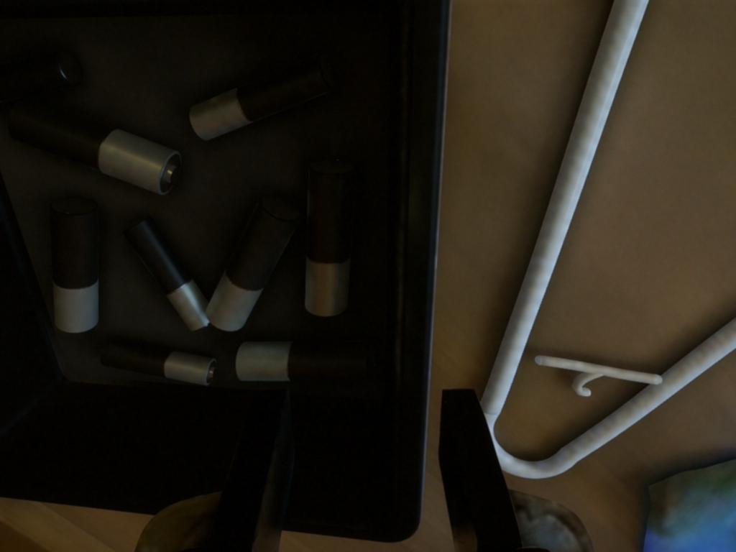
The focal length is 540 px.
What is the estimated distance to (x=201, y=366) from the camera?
205mm

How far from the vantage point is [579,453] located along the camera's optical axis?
0.202m

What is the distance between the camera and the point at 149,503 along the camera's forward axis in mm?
187

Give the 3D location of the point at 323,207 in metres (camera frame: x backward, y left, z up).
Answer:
(-0.160, 0.013, 0.020)

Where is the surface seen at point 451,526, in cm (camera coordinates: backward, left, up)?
(-10.6, -1.6, -4.9)

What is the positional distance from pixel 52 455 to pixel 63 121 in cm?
12.4

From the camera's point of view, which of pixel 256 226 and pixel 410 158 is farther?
pixel 256 226

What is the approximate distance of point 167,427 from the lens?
0.688ft

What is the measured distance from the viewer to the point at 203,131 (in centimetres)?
15.9

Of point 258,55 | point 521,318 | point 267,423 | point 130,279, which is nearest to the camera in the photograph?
point 267,423

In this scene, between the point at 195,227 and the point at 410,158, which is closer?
the point at 410,158

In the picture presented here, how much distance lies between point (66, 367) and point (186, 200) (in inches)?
4.01

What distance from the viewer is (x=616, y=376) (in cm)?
18.6

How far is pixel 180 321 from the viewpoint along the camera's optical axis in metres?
0.206

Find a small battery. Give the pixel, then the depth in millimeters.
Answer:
(173, 272), 186 millimeters

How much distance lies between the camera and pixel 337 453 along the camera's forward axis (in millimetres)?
197

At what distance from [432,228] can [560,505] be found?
2.45 inches

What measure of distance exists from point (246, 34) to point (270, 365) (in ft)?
0.355

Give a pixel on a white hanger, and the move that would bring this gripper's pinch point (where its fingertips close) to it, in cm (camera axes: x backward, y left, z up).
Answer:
(519, 330), offset (-6.2, -5.1, 1.3)
